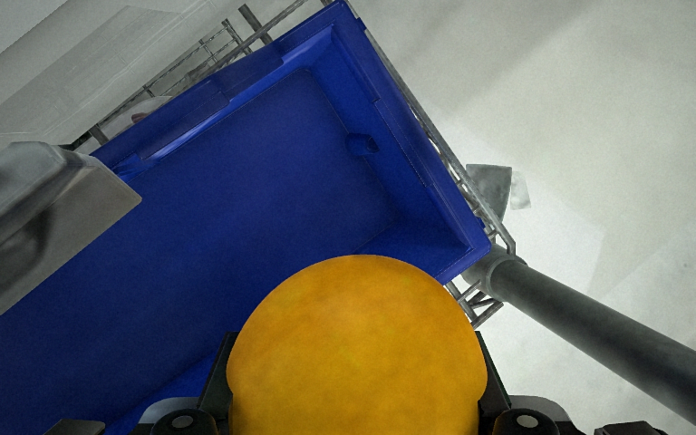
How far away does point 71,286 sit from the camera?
0.33 m

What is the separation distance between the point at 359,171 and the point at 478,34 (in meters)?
0.84

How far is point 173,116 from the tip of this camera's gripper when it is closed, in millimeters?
99

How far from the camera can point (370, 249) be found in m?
0.35

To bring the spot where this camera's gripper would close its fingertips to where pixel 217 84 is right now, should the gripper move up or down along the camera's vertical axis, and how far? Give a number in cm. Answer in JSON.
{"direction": "up", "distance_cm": 8.3}

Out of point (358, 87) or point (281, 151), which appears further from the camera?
point (281, 151)

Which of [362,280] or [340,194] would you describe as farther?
[340,194]

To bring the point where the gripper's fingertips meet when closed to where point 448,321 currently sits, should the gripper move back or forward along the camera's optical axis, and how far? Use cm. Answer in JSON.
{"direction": "back", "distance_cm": 3.5}

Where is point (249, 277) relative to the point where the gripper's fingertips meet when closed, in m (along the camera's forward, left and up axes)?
(0.185, 0.058, 0.004)

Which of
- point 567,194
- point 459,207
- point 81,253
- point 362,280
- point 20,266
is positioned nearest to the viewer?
point 20,266

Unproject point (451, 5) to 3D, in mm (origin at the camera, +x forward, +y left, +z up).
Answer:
(1081, -184, 375)

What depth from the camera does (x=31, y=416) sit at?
0.34 meters

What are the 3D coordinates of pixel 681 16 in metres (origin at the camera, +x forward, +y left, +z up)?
(1.184, -0.647, 0.390)

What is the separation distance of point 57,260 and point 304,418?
0.06 m

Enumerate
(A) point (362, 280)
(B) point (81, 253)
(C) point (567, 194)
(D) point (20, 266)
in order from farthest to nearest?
(C) point (567, 194) → (B) point (81, 253) → (A) point (362, 280) → (D) point (20, 266)

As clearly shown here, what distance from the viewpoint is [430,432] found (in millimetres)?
118

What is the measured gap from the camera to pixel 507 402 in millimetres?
127

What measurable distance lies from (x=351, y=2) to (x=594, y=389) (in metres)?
0.93

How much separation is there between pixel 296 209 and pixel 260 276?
0.04m

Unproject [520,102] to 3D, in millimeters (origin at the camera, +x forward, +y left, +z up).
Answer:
(1141, -323, 215)

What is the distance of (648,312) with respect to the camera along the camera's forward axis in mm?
1284

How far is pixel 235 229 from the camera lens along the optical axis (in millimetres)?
344

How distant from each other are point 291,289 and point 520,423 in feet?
0.18

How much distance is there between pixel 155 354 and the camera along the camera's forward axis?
13.61 inches

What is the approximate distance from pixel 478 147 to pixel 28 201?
43.09 inches

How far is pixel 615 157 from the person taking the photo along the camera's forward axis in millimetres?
1204

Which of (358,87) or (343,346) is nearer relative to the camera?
(343,346)
